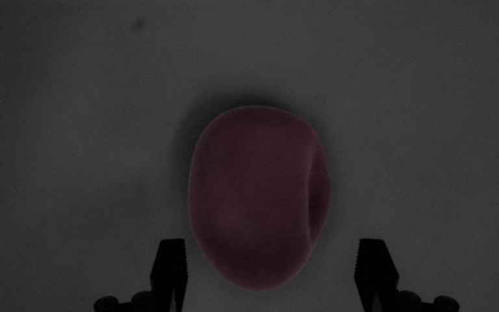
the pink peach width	6.0 cm
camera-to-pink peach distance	16.1 cm
